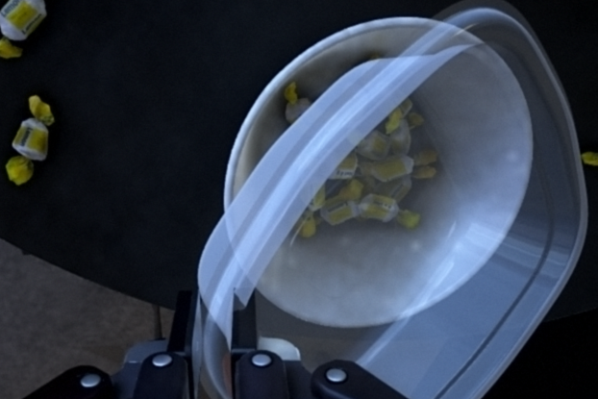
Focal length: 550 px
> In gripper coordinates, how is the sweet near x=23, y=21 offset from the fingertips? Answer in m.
0.101m to the left, 0.086m up and 0.143m forward.
